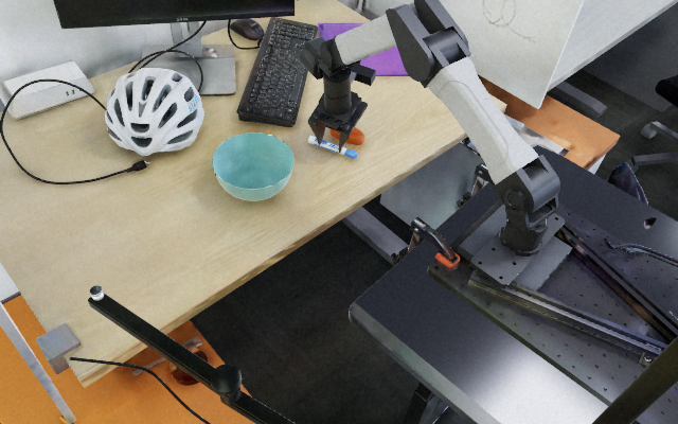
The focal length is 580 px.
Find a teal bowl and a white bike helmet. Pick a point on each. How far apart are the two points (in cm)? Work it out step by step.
Teal bowl: at (249, 153), depth ≈ 129.1 cm
White bike helmet: at (162, 113), depth ≈ 123.7 cm
Offset in the image plane ≈ 19.2 cm
Depth offset = 129.1 - 123.7 = 5.4 cm
Distance = sqrt(offset in the image plane^2 + depth offset^2) = sqrt(19.2^2 + 5.4^2) = 19.9 cm
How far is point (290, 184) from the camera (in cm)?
126.8
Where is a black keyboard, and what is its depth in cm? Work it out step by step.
Location: (277, 59)
Opposite edges: (252, 66), (306, 79)
Apparent size = sqrt((306 - 252)^2 + (79 - 66)^2) = 56 px
Physical size ≈ 14.2 cm
Depth = focal length * physical size / apparent size = 580 * 14.2 / 56 = 147.1 cm
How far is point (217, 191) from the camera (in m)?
1.240
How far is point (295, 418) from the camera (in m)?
1.716
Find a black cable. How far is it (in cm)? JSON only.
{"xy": [141, 166], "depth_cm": 125.7}
